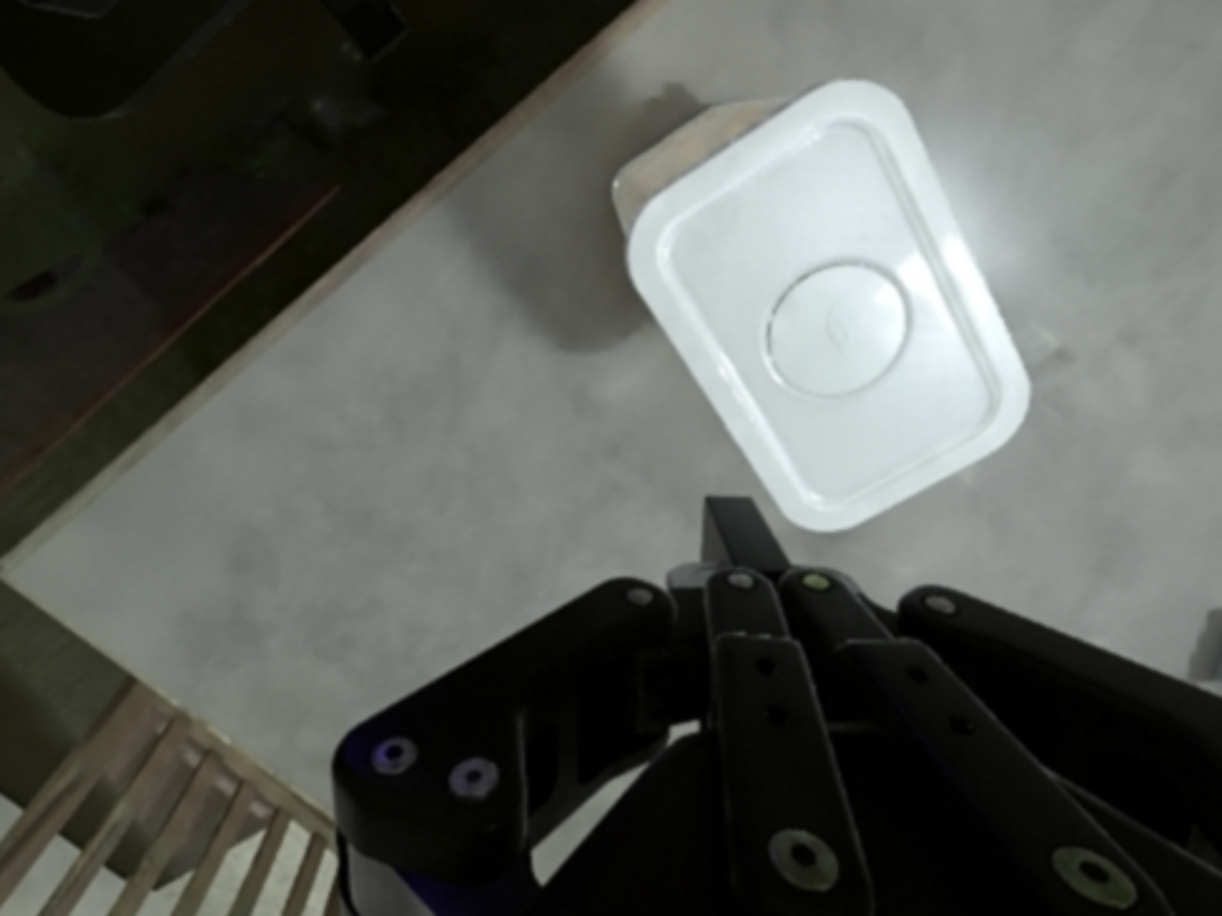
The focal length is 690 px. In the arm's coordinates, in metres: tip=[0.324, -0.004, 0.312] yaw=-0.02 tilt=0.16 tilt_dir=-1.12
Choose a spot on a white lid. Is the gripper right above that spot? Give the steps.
White lid: pixel (866, 405)
Going straight down, the gripper lands at: (618, 279)
Offset right in the picture: about 0.080 m
Offset up in the picture: about -0.011 m
Picture right, in the arm's axes = (cos(yaw), sin(yaw)) = (cos(-0.02), sin(-0.02)) = (1.000, -0.020)
Picture up, in the arm's axes = (-sin(yaw), cos(yaw)) = (0.020, 1.000)
Move = offset right * picture right + offset up * picture up = 0.080 * (1.000, -0.020) + (-0.011) * (0.020, 1.000) = (0.080, -0.013) m
Goal = tip + move = (0.324, -0.004) + (0.080, -0.013) = (0.404, -0.017) m
Distance to move = sqrt(0.080^2 + (-0.013)^2) = 0.081 m
Lined up (within 0.02 m)? 0.081 >= 0.02, so no
